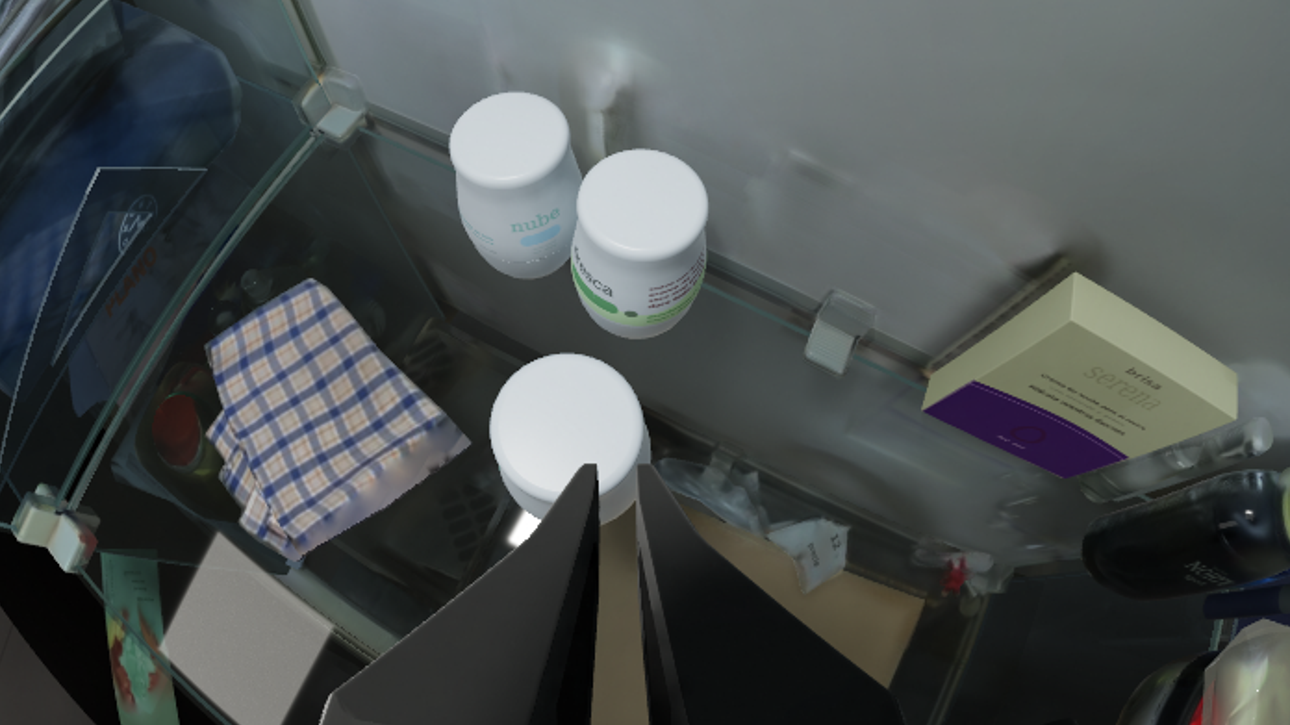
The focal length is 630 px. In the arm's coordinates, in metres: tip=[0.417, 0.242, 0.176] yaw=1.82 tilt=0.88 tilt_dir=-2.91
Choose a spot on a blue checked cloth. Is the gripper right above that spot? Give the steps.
Blue checked cloth: pixel (312, 460)
Where the gripper would land: (615, 532)
Error right in the picture ~ -0.132 m
Error up in the picture ~ 0.023 m
Picture right, in the arm's axes = (cos(yaw), sin(yaw)) = (cos(1.82), sin(1.82)) = (-0.247, 0.969)
Picture up, in the arm's axes = (-sin(yaw), cos(yaw)) = (-0.969, -0.247)
Move = error right * picture right + error up * picture up = -0.132 * (-0.247, 0.969) + 0.023 * (-0.969, -0.247) = (0.010, -0.134) m
Goal = tip + move = (0.417, 0.242) + (0.010, -0.134) = (0.427, 0.108) m
Length of the move = sqrt(0.010**2 + (-0.134)**2) = 0.134 m
Lined up (within 0.02 m)? 0.134 >= 0.02, so no
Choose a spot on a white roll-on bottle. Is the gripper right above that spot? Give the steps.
White roll-on bottle: pixel (657, 216)
Where the gripper would land: (615, 532)
Error right in the picture ~ 0.014 m
Error up in the picture ~ 0.097 m
Picture right, in the arm's axes = (cos(yaw), sin(yaw)) = (cos(1.82), sin(1.82)) = (-0.247, 0.969)
Picture up, in the arm's axes = (-sin(yaw), cos(yaw)) = (-0.969, -0.247)
Move = error right * picture right + error up * picture up = 0.014 * (-0.247, 0.969) + 0.097 * (-0.969, -0.247) = (-0.097, -0.010) m
Goal = tip + move = (0.417, 0.242) + (-0.097, -0.010) = (0.320, 0.232) m
Length of the move = sqrt((-0.097)**2 + (-0.010)**2) = 0.098 m
Lined up (within 0.02 m)? 0.098 >= 0.02, so no
